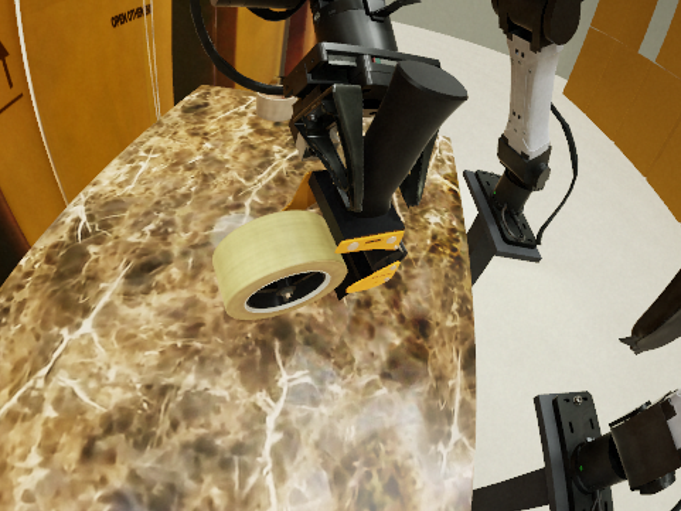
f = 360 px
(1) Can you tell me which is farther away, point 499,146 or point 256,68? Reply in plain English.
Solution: That's point 256,68.
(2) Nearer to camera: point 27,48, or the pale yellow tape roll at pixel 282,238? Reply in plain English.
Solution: It's the pale yellow tape roll at pixel 282,238.
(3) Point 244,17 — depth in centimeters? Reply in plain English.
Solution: It's 126.2 cm away.
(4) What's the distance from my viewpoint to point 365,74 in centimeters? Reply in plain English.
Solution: The depth is 19.6 cm.
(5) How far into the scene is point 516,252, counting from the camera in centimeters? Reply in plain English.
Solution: I'd say 53.9 cm.
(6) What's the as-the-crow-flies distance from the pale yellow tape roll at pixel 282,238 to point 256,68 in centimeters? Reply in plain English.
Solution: roughly 169.3 cm
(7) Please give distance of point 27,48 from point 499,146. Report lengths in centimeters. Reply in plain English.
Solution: approx 86.2 cm
